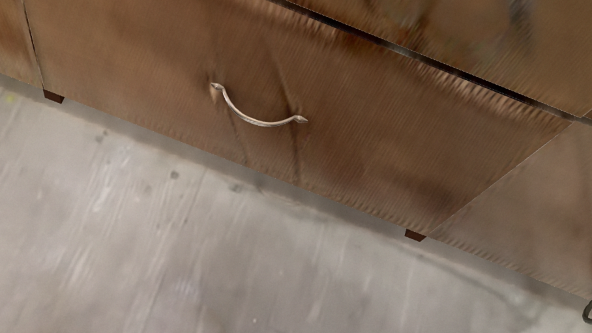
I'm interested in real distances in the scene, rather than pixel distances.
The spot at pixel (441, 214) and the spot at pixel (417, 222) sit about 5 cm from each other.
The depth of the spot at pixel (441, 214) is 87 cm.
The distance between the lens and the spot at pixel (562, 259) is 88 cm.
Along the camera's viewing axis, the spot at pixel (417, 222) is 92 cm out.
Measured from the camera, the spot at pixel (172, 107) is 84 cm away.
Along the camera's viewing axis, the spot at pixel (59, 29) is 77 cm out.
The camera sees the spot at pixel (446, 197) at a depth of 83 cm.
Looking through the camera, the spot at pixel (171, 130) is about 90 cm away.
